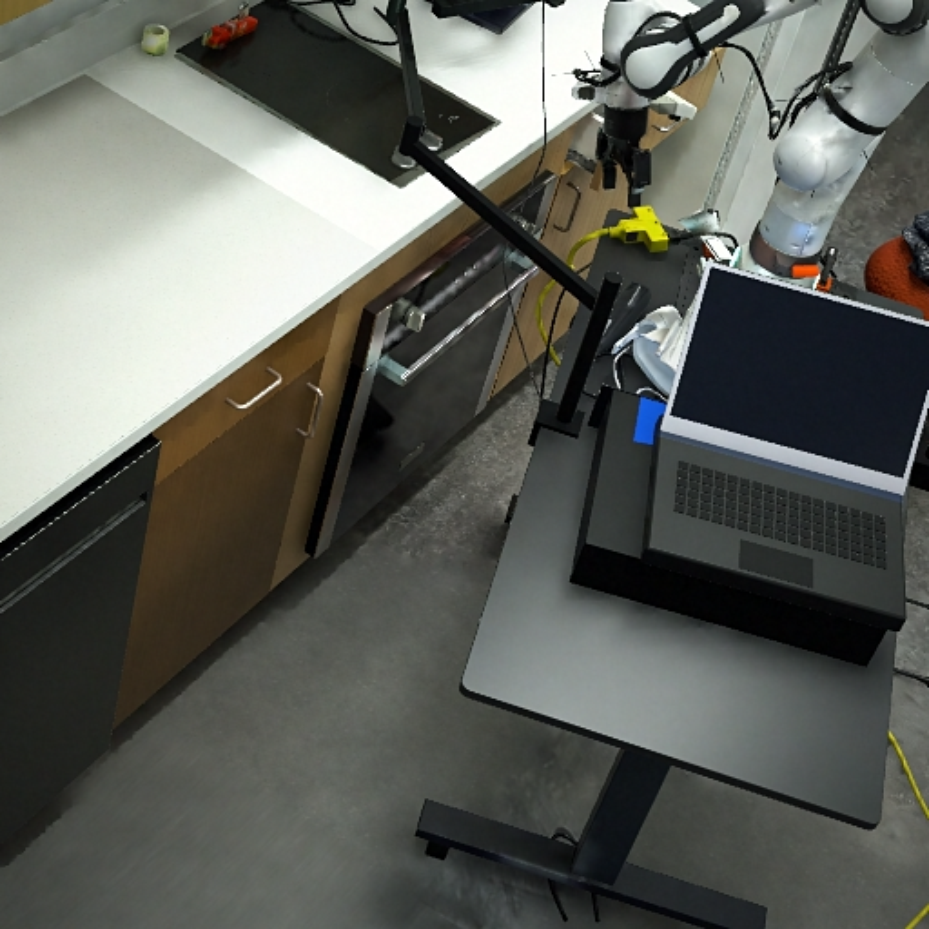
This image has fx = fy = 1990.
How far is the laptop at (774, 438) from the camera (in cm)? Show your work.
Actual size ≈ 38.2 cm
Endpoints: (666, 409), (908, 475)
Size in the image = √((908 - 666)² + (475 - 409)²) = 251 px
Distance = focal length × actual size / size in the image = 1990 × 38.2 / 251 = 302.9 cm
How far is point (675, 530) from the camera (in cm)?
282.1
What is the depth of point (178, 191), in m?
3.103
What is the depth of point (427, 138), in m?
3.336
